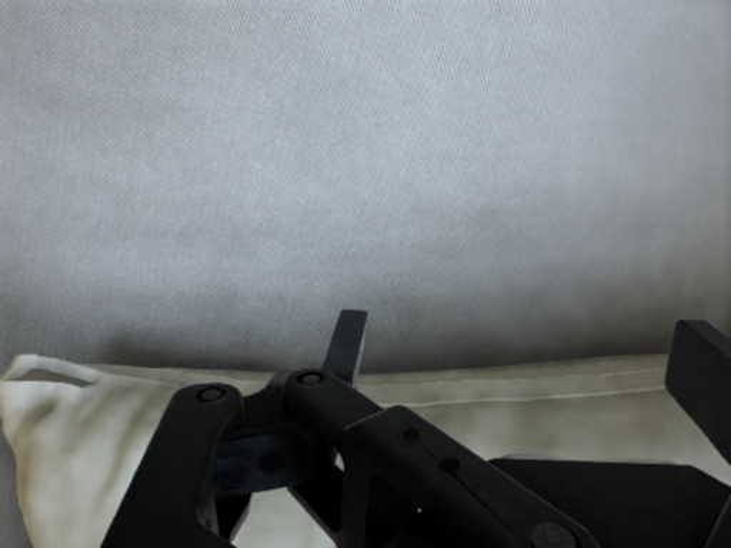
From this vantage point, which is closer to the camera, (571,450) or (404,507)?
(404,507)

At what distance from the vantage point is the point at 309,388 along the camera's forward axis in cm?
11.0

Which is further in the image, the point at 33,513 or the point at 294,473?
the point at 33,513

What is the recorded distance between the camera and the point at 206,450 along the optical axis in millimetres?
94

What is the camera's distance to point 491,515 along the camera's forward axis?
0.243ft

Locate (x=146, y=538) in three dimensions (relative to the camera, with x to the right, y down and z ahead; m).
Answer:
(-0.029, 0.035, 0.076)

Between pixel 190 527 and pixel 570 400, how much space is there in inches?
7.24

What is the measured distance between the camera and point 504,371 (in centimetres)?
25.8

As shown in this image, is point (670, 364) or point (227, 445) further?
point (670, 364)

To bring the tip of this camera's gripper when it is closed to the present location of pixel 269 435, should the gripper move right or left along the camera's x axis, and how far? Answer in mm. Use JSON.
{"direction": "left", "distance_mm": 61}

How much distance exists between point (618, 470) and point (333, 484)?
0.055m

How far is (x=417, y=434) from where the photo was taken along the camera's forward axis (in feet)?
0.294

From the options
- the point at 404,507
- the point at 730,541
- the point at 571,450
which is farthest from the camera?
the point at 571,450

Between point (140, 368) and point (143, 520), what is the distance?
0.593ft

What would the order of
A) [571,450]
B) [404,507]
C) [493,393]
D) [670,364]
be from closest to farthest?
[404,507]
[670,364]
[571,450]
[493,393]

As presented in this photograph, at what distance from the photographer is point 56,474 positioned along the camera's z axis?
207mm

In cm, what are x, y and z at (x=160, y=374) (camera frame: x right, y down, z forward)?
(-8.8, 4.3, 24.4)

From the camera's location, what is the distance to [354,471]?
0.095 m

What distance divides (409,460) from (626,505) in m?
0.033

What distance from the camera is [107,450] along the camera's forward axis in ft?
0.685

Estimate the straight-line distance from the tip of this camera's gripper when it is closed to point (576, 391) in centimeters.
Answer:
8.3

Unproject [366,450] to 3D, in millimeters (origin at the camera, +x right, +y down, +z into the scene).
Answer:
(0, 28, 91)

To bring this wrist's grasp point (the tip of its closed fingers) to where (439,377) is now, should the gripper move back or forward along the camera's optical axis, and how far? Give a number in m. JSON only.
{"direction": "forward", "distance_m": 0.086}

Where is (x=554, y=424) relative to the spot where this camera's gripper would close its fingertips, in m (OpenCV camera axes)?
(0.029, 0.042, 0.046)

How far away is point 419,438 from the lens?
88 mm

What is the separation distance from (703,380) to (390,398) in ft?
0.408

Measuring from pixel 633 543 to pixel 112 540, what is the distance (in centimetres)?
7.1
